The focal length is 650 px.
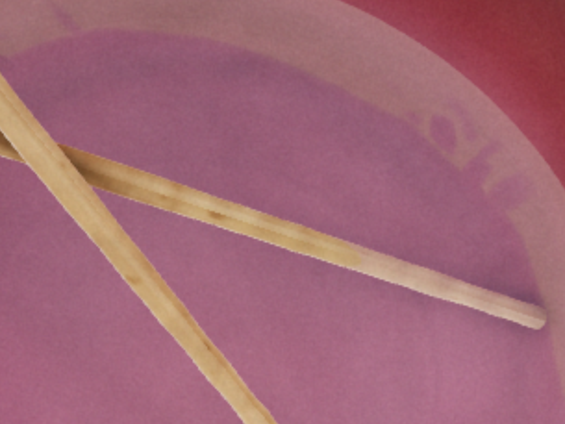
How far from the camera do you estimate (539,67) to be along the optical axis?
20.1 cm

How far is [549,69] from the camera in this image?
0.649ft

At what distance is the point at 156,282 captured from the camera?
0.749 ft

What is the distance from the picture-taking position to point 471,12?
0.202 meters
